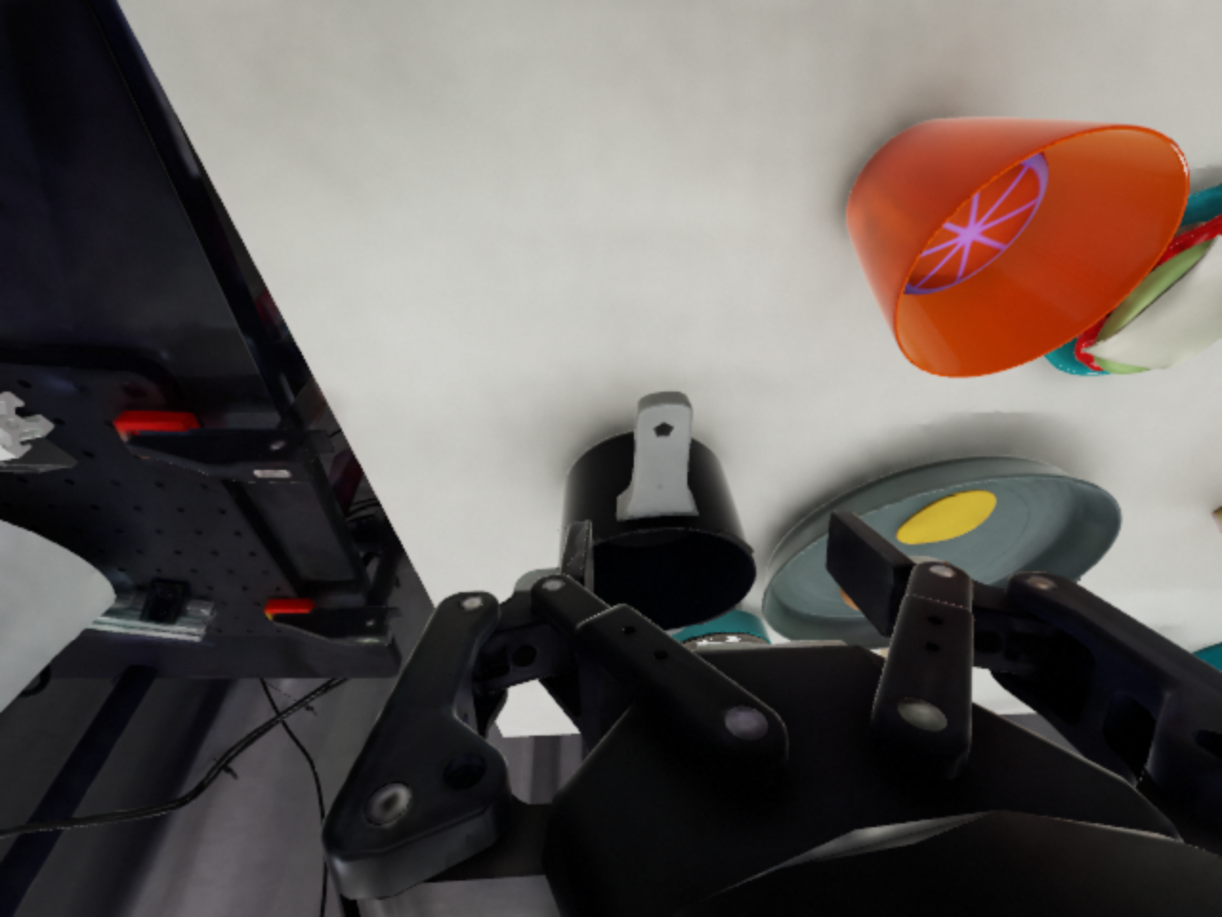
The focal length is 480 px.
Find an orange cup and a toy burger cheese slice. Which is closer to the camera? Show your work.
Orange cup: pixel (1119, 191), depth ≈ 15.1 cm
Toy burger cheese slice: pixel (932, 528), depth ≈ 36.8 cm
Comparison: 15.1 < 36.8
Closer: orange cup
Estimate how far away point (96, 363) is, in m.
0.25
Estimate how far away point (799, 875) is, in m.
0.04
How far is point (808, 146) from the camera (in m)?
0.19
